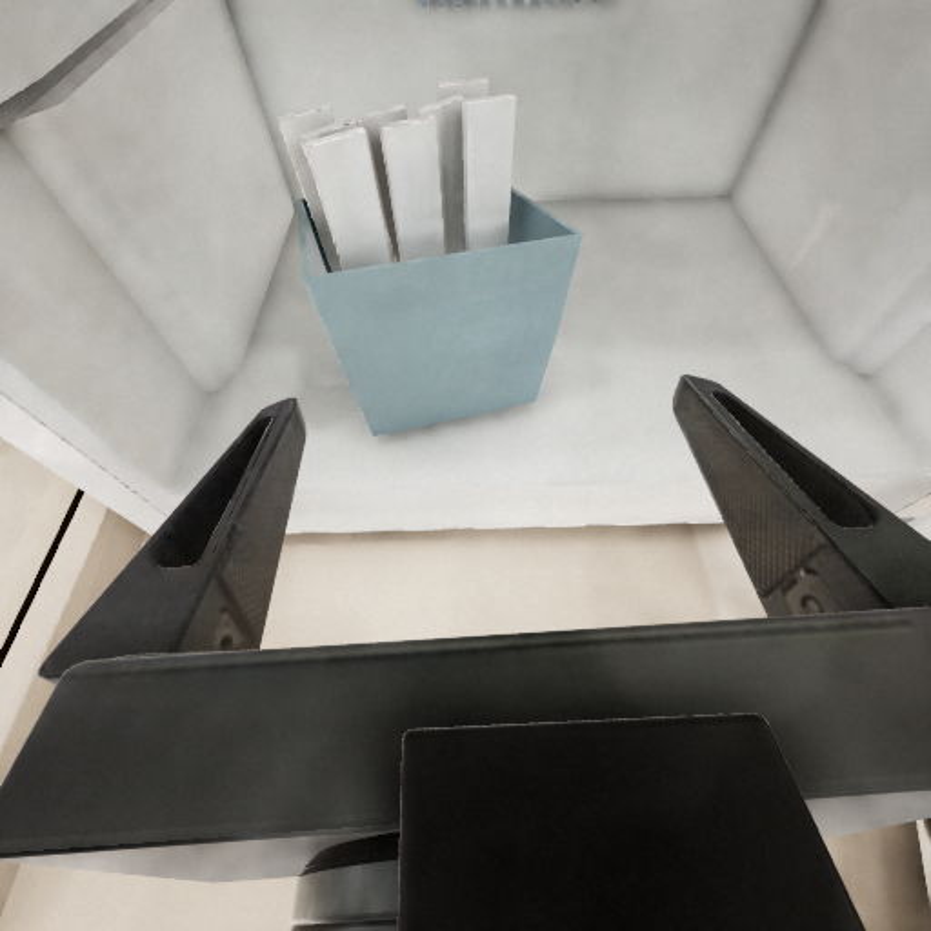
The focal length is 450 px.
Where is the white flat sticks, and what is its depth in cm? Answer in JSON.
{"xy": [388, 166], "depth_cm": 13.8}
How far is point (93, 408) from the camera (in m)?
0.147
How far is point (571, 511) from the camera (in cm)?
20.4
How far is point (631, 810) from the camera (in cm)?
3.0
